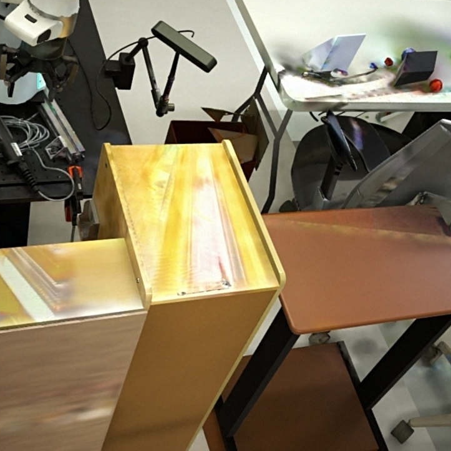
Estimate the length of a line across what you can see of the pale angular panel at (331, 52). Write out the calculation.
Real size ≈ 17.9 cm
Endpoints: (301, 55), (356, 51)
Size in the image = √((356 − 301)² + (55 − 51)²) = 55 px
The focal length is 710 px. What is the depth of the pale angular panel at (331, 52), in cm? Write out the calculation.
Distance = focal length × real size ÷ size in the image = 710 × 17.9 ÷ 55 = 231.1 cm
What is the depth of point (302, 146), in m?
2.497
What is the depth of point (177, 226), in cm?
140.5
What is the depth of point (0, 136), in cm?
171.4
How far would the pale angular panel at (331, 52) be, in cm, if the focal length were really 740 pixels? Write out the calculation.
Distance = focal length × real size ÷ size in the image = 740 × 17.9 ÷ 55 = 240.8 cm
